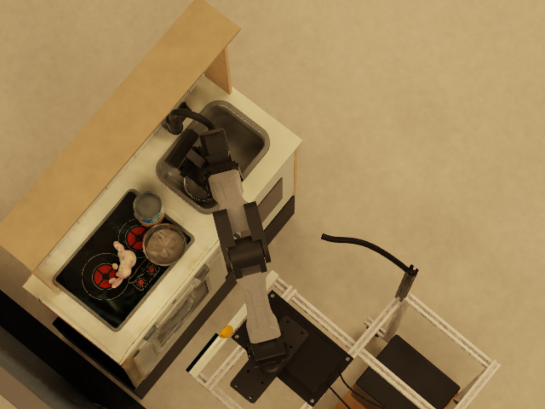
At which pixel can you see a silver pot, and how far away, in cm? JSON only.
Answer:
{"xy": [169, 247], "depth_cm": 313.8}

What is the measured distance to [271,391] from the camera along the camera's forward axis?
12.270ft

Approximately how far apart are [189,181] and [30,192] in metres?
0.579

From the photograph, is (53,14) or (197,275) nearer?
(197,275)

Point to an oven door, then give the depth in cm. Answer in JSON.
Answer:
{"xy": [214, 279], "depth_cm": 341.6}

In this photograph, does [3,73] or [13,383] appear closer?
[13,383]

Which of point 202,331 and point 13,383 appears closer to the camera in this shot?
point 13,383

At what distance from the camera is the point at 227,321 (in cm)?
378.8

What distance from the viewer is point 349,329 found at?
12.402 feet

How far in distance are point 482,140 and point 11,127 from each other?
1326mm

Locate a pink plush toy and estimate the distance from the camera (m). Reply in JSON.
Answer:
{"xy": [126, 256], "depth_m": 3.104}

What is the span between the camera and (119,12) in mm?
4014

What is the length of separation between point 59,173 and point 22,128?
123.2cm

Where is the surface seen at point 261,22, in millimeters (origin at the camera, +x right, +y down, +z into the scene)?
(-31, -522, 4003)

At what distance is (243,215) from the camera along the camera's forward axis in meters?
2.785

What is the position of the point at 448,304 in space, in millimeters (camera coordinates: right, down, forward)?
(479, 273, 3795)

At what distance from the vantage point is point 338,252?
3.833m

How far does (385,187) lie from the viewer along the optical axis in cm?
387.9

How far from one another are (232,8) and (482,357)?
141.7cm

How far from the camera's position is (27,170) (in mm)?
3898
